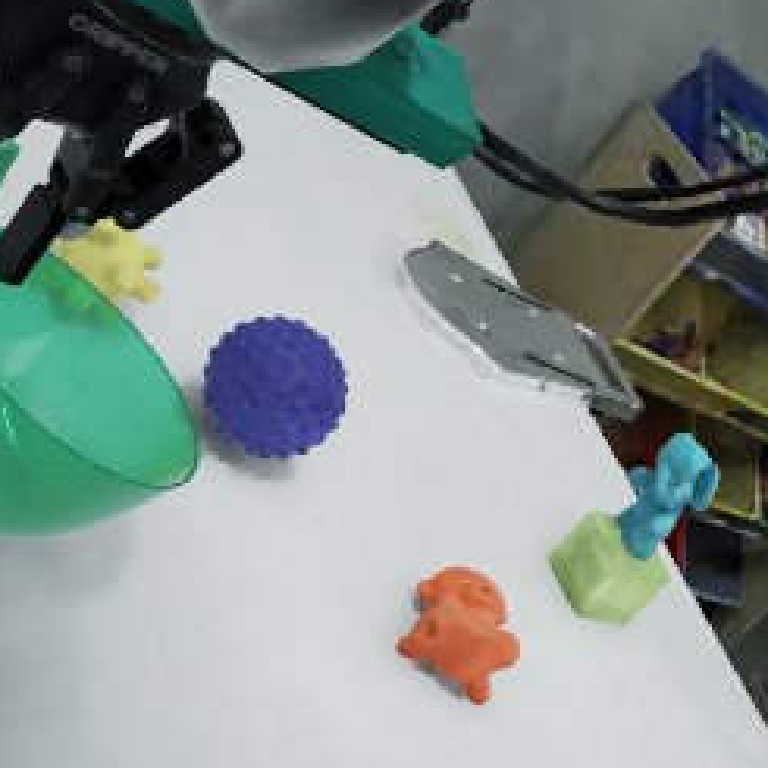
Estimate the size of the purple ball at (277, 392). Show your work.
True span ≈ 8.2 cm
Opposite edges: (242, 322), (307, 451)
Span in the image = √((307 - 242)² + (451 - 322)²) = 144 px
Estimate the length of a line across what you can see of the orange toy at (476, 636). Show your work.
True span ≈ 6.1 cm
Opposite edges: (426, 604), (514, 661)
Span in the image = √((514 - 426)² + (661 - 604)²) = 105 px
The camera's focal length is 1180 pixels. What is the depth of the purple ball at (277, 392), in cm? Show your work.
Depth = focal length · true span / span in the image = 1180 · 8.2 / 144 = 67.2 cm
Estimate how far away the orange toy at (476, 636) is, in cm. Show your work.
Depth = focal length · true span / span in the image = 1180 · 6.1 / 105 = 68.6 cm
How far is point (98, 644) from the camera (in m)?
0.533
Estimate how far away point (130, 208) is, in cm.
45.9
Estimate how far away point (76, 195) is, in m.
0.444
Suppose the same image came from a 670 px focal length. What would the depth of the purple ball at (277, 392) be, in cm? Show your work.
Depth = focal length · true span / span in the image = 670 · 8.2 / 144 = 38.2 cm
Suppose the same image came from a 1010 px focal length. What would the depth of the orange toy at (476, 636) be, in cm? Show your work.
Depth = focal length · true span / span in the image = 1010 · 6.1 / 105 = 58.7 cm
